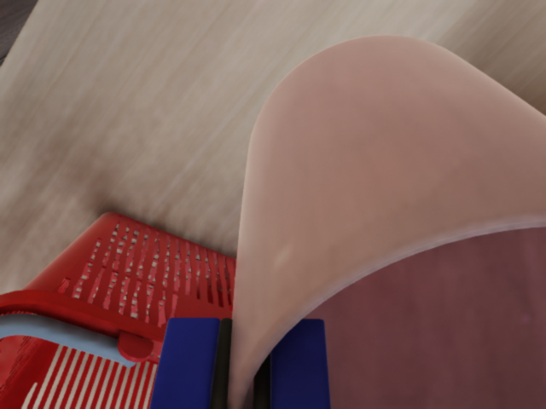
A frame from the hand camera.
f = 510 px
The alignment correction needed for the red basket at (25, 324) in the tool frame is 10.1 centimeters left and 8.4 centimeters down.
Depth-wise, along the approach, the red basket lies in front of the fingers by 9.4 centimeters.
